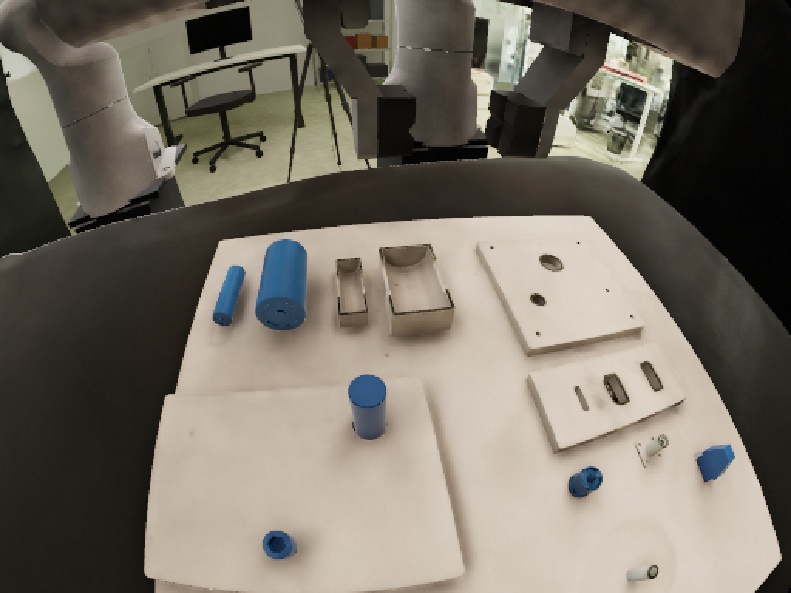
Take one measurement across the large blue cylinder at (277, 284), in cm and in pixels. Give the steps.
True size ≈ 3.1 cm
Edges: (259, 283), (307, 286)
Apparent size = √((307 − 259)² + (286 − 283)²) = 48 px
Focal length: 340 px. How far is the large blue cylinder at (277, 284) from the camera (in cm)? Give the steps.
Distance from the camera = focal length × true size ÷ apparent size = 340 × 3.1 ÷ 48 = 22.0 cm
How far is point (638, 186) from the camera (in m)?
0.421
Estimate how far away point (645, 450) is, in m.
0.150
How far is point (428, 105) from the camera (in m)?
0.422
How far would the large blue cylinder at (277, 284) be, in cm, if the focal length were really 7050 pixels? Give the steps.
Distance from the camera = focal length × true size ÷ apparent size = 7050 × 3.1 ÷ 48 = 455.3 cm
